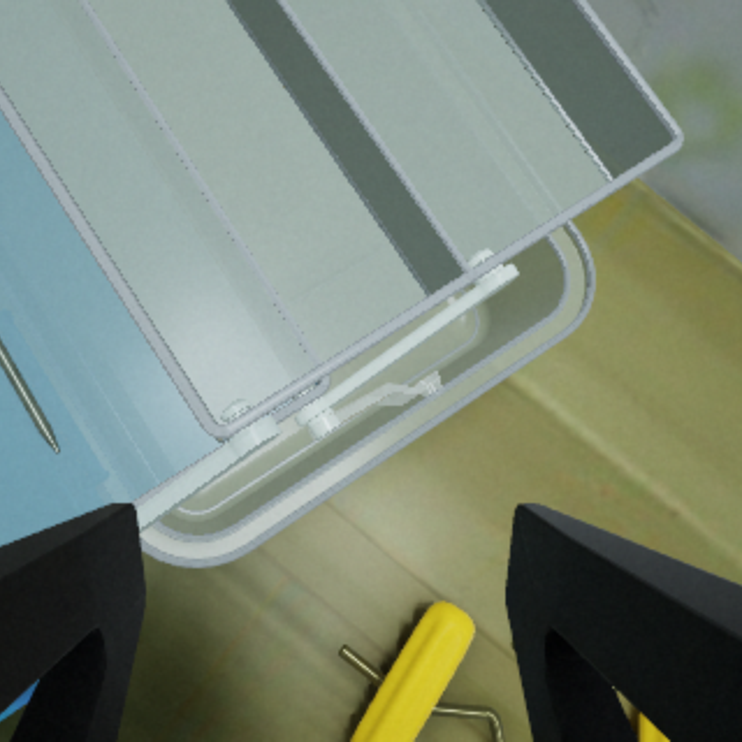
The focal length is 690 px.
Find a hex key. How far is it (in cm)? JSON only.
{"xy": [495, 717], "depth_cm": 23.9}
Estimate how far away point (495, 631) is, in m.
0.250
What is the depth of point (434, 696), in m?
0.221
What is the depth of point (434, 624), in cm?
22.7
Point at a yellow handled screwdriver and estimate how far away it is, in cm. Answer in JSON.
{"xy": [444, 631], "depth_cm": 22.4}
